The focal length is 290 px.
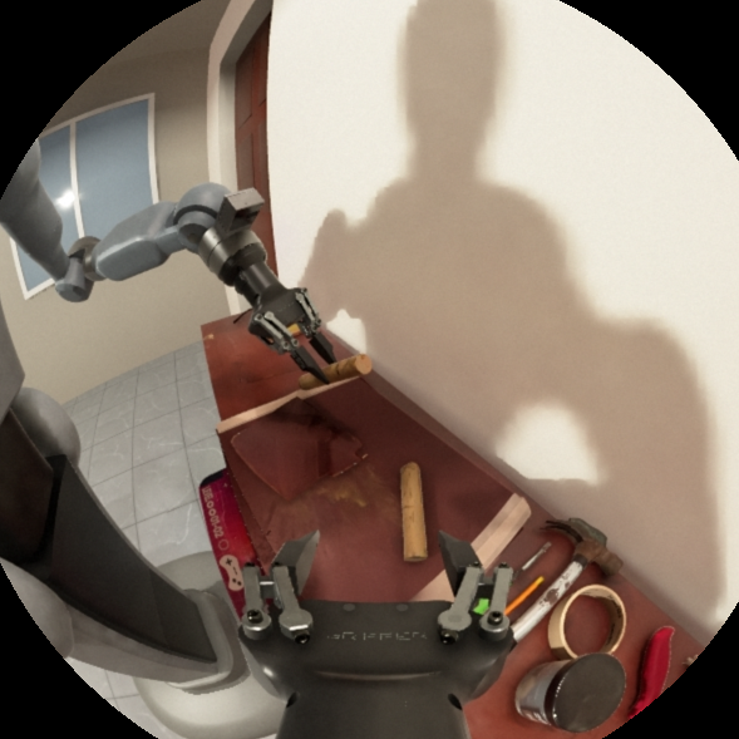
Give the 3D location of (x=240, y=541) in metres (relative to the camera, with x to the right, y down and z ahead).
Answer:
(-0.157, 0.203, 0.281)

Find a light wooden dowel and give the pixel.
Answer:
(358, 365)

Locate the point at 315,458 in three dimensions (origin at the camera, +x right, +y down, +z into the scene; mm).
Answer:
(-72, 117, 367)

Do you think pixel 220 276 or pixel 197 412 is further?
pixel 197 412

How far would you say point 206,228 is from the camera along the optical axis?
11.99 inches

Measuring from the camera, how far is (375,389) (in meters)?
0.504

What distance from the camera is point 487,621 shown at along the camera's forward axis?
0.200 feet

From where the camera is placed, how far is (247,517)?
29.4 centimetres

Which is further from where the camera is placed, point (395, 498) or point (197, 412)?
point (197, 412)

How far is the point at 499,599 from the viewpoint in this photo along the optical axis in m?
0.072

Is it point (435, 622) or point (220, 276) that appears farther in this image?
point (220, 276)

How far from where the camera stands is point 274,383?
525 mm

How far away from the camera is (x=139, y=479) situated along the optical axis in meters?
1.043

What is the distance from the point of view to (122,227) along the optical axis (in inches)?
12.11

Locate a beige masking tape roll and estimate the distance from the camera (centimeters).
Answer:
(556, 645), 14.1 centimeters

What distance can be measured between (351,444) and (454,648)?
335mm

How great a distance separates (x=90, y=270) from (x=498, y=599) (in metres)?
0.646

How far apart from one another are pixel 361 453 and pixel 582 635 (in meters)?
0.362

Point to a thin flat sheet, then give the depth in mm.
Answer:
(296, 463), 360 mm

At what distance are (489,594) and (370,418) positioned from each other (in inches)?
13.47
